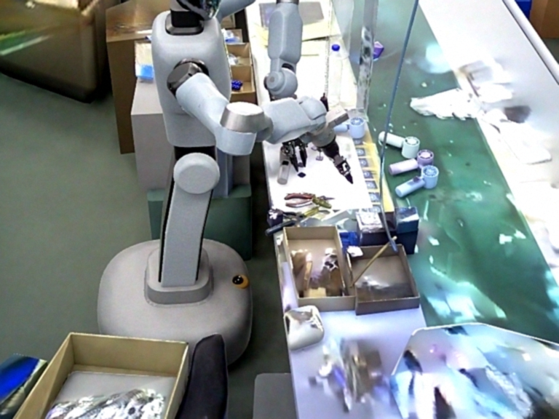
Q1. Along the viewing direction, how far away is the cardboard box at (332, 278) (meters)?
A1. 2.37m from the camera.

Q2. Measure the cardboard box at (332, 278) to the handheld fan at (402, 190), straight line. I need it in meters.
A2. 0.45m

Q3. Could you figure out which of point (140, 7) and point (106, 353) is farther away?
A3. I think point (140, 7).

